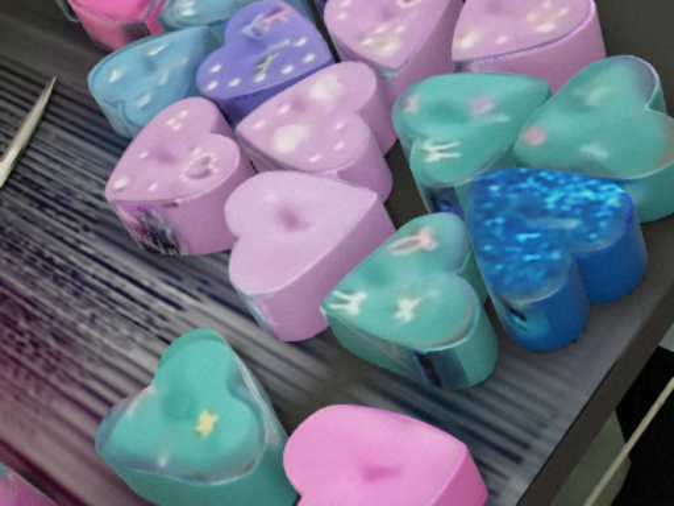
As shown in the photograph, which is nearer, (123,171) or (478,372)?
(478,372)

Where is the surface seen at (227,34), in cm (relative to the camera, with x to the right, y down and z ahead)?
(-3.3, -6.5, 36.6)

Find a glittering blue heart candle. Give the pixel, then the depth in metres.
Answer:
(579,233), 0.284 metres

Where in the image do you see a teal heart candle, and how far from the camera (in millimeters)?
[408, 326], 288 millimeters

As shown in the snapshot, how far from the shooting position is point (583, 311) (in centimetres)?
29.0

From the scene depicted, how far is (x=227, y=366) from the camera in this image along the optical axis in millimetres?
294

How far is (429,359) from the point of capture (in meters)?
0.284

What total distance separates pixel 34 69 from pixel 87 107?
3.5 centimetres

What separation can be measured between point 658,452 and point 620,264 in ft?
1.451

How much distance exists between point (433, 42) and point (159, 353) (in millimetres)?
115

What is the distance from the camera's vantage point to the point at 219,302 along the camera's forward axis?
33.7 cm

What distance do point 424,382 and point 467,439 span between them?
0.018 metres

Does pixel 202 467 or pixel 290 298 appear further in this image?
pixel 290 298

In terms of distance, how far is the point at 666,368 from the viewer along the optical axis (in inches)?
28.56

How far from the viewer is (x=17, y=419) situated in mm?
336

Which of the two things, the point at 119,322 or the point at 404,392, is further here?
the point at 119,322

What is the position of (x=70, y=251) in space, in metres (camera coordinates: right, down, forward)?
(-0.080, -0.001, 0.367)

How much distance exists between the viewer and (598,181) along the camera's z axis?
0.290 meters

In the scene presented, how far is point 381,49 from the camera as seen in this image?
1.122 ft
